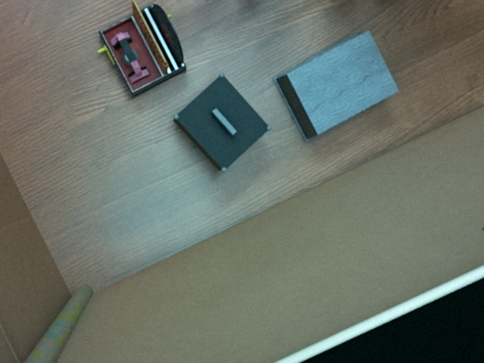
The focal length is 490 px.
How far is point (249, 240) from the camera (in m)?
0.985
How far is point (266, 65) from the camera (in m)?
1.189
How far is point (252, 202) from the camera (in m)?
1.200
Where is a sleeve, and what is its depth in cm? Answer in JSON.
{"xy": [137, 17], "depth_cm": 105.2}
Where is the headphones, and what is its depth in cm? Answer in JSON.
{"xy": [118, 42], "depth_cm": 111.2}
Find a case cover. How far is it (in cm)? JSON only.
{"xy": [208, 115], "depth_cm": 107.6}
